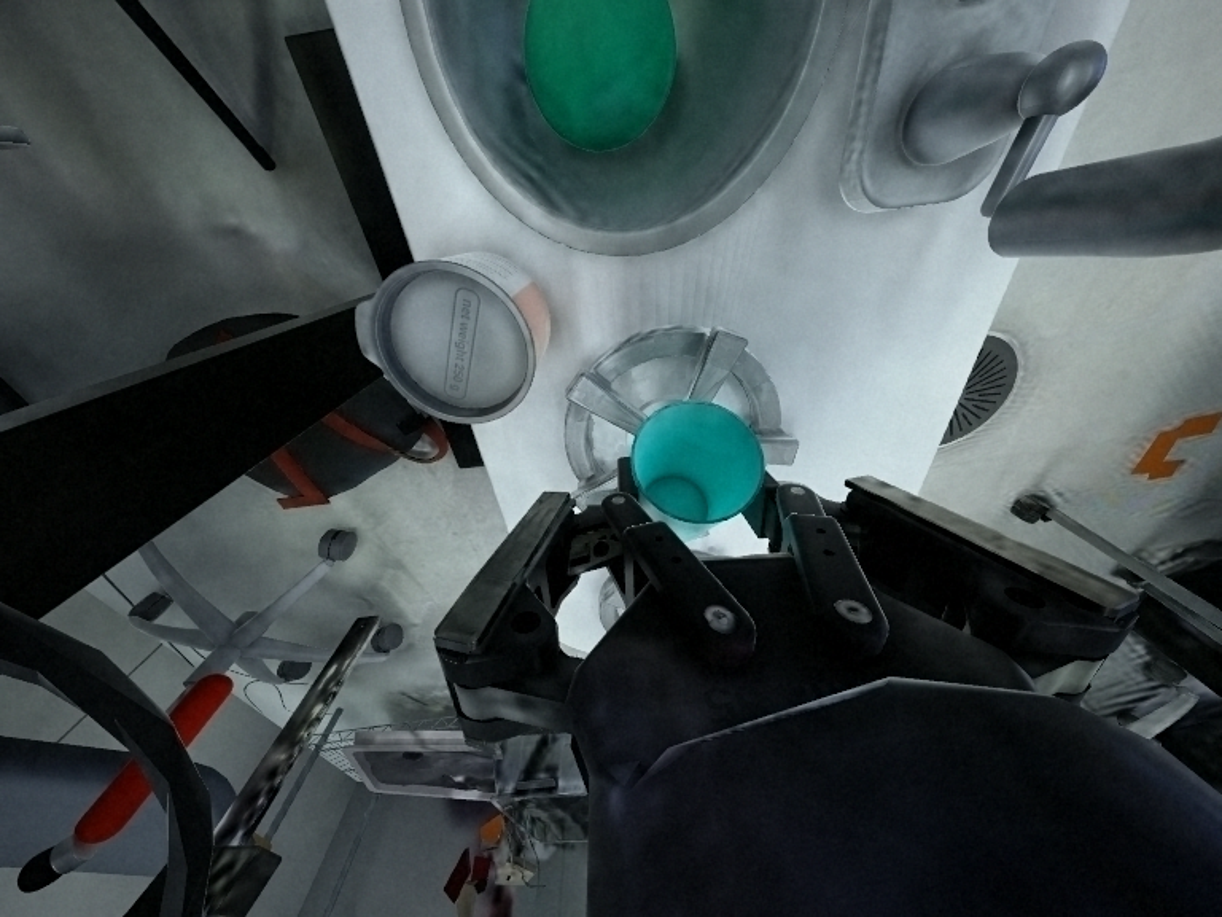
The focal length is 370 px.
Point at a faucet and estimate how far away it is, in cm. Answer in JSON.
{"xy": [1171, 180], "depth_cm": 6.8}
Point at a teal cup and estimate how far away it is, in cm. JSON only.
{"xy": [713, 460], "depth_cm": 17.2}
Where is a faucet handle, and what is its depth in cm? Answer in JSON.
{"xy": [939, 128], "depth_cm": 13.3}
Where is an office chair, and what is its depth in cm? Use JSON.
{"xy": [249, 632], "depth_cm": 83.3}
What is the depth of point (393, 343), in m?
0.157
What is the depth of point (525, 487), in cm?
25.9
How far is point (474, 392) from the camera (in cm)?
16.9
